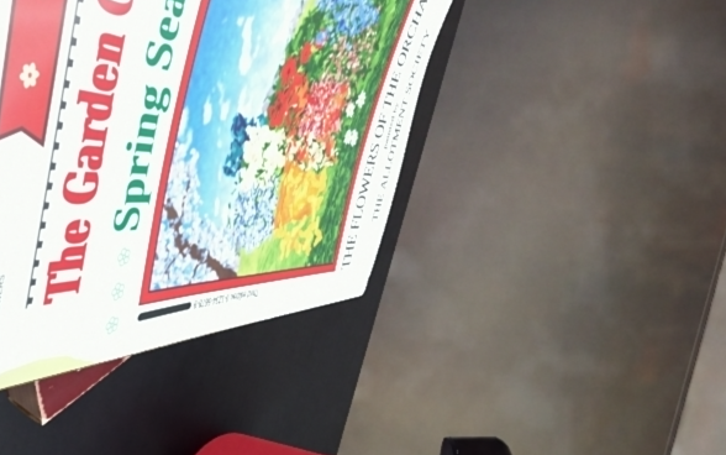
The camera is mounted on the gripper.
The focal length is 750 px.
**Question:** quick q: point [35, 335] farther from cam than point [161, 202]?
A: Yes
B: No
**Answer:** B

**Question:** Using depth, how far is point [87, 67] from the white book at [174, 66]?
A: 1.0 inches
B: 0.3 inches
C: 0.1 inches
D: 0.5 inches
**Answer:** A

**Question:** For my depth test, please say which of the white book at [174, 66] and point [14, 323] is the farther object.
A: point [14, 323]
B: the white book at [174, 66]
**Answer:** B

